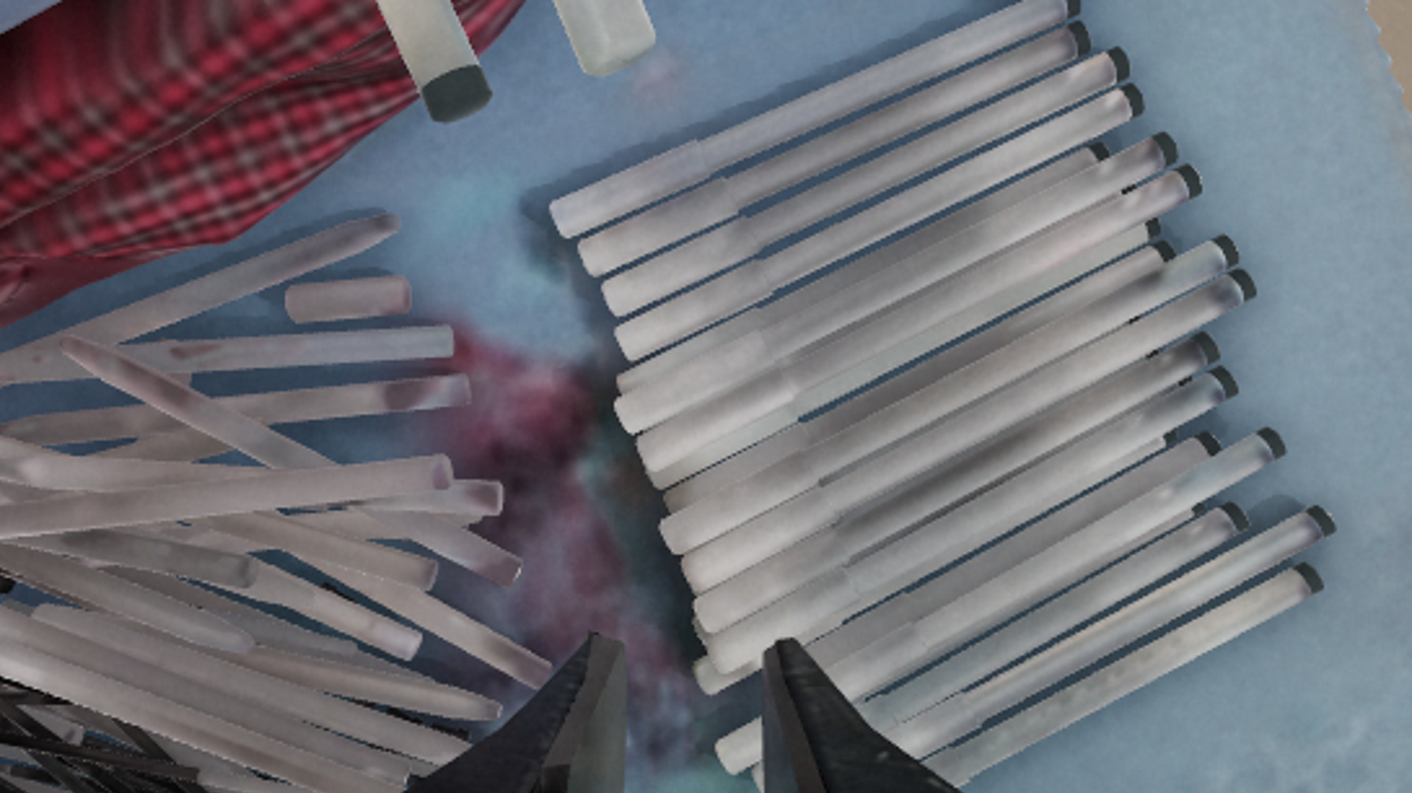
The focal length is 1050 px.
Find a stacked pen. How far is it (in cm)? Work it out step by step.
Pixel: (755, 638)
Edge pixels: (712, 659), (1233, 378)
Apparent size = sqrt((1233 - 712)**2 + (659 - 378)**2) = 592 px
True size ~ 14.7 cm
Distance = focal length * true size / apparent size = 1050 * 14.7 / 592 = 26.1 cm
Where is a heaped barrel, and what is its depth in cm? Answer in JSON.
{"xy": [169, 402], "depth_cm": 26.1}
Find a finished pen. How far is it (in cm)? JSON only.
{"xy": [1263, 597], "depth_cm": 27.1}
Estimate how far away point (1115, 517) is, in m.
0.266
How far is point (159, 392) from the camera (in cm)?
26.1
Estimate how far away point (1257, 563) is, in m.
0.269
